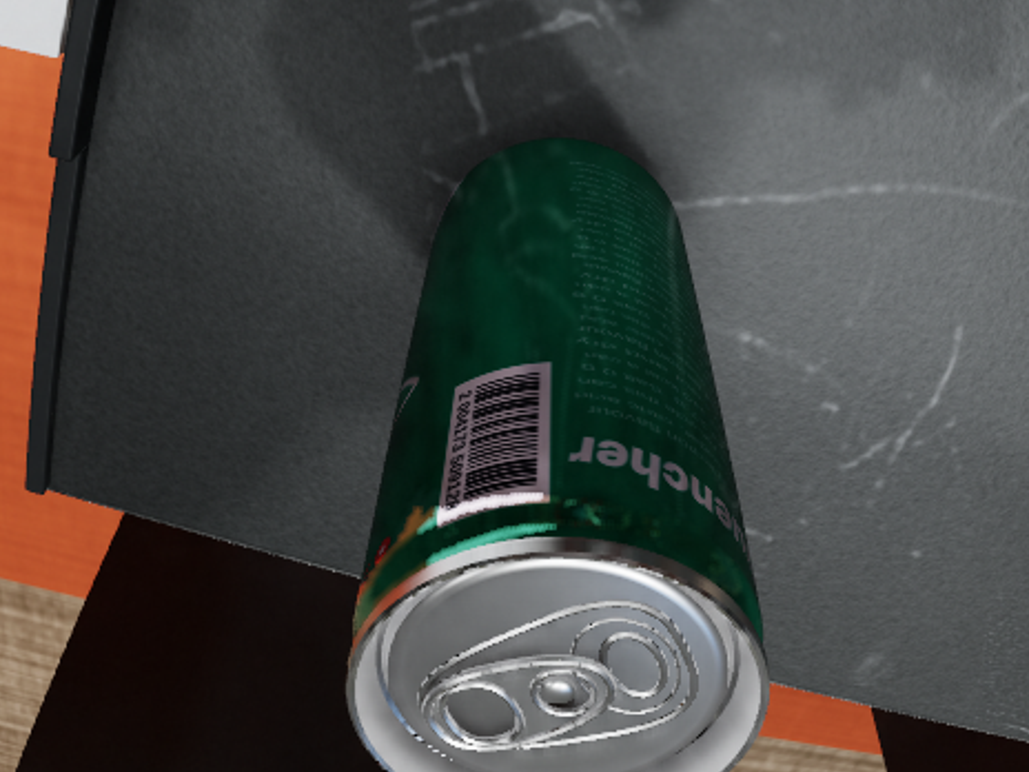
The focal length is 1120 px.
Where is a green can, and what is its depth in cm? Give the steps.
Pixel: (575, 338)
Edge pixels: (373, 519), (729, 454)
Size in the image = sqrt((729 - 373)^2 + (519 - 454)^2) = 362 px
Physical size ≈ 4.8 cm
Depth = focal length * physical size / size in the image = 1120 * 4.8 / 362 = 14.9 cm
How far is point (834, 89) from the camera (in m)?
0.216
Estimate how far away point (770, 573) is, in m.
0.298
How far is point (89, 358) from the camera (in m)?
0.255
